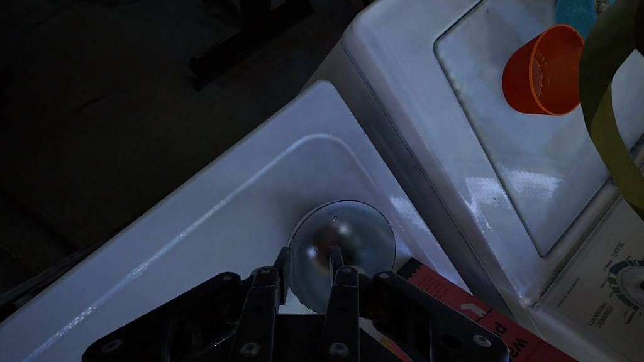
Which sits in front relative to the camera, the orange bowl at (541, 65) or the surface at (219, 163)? the surface at (219, 163)
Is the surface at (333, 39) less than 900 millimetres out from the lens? no
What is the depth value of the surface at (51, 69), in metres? 0.874 metres
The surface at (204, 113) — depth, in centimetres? 104.6 centimetres
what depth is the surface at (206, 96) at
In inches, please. 41.0 inches
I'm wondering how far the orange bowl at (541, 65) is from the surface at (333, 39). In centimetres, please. 104.2 centimetres
